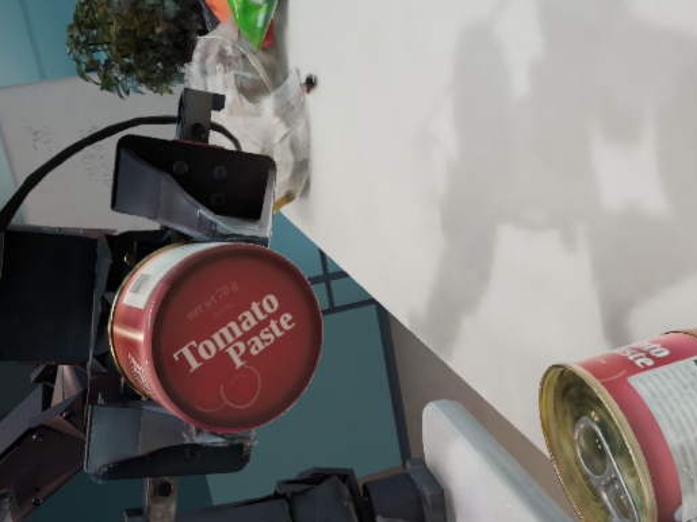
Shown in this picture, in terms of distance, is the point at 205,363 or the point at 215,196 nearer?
the point at 205,363

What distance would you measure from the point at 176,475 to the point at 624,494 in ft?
0.52

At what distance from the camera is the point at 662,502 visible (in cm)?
16.6

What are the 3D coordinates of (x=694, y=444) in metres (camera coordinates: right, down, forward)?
(0.085, 0.045, 0.167)

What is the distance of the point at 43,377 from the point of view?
40.6 cm

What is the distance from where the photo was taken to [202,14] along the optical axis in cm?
113.4

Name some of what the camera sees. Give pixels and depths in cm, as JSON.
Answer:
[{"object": "red can", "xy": [229, 311], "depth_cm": 18.7}, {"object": "pot plant", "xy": [115, 12], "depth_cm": 101.3}]

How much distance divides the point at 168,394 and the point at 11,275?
0.12 metres

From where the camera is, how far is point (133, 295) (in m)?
0.19

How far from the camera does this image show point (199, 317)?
0.18 metres

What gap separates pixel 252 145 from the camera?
2.927ft

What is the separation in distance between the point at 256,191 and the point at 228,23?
0.73 meters

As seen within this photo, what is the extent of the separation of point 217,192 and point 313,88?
1.813ft

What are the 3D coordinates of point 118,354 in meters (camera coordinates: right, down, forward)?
(-0.068, 0.028, 0.203)

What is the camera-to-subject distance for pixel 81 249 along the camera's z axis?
0.891ft

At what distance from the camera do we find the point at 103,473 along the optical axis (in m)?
0.25

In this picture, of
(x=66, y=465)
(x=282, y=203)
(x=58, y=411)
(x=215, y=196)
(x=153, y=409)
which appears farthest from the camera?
(x=282, y=203)

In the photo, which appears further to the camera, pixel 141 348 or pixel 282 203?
pixel 282 203
